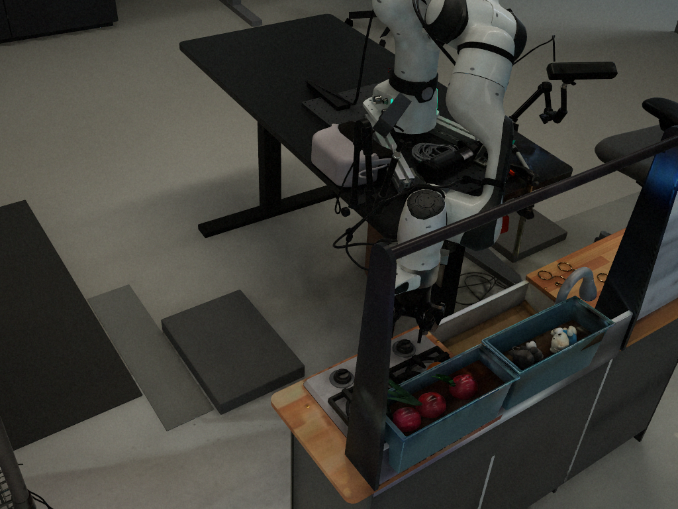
Input: At what distance from the camera does the red radish at (x=436, y=407) appear in m? Return JSON.
Output: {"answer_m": 1.27}
Input: The point at (x=540, y=475) is how far from the camera in m? Return JSON.
Output: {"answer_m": 1.83}
Input: I want to know how far the faucet spout at (x=590, y=287) is from the camera. Use m. Return JSON.
Output: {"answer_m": 1.55}
Input: Okay, the toy radish at (x=459, y=390) versus the point at (x=239, y=328): which one's closer to the camera? Return JSON.
Output: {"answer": "toy radish at (x=459, y=390)"}
Input: Which has the larger distance to the camera, the point at (x=380, y=350) or the grey plush toy at (x=523, y=354)? Return JSON.
Output: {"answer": "grey plush toy at (x=523, y=354)"}
Input: Distance of the point at (x=320, y=388) from the lens in m? Return JSON.
Output: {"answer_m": 1.49}
Input: I'd like to know which is nearer the camera: the point at (x=187, y=397) or the point at (x=343, y=434). Return JSON.
Output: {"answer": "point at (x=343, y=434)"}
Input: Now find how far the faucet spout at (x=590, y=287) is from the toy radish at (x=459, y=390). Use m. Return JSON.
Output: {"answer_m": 0.43}
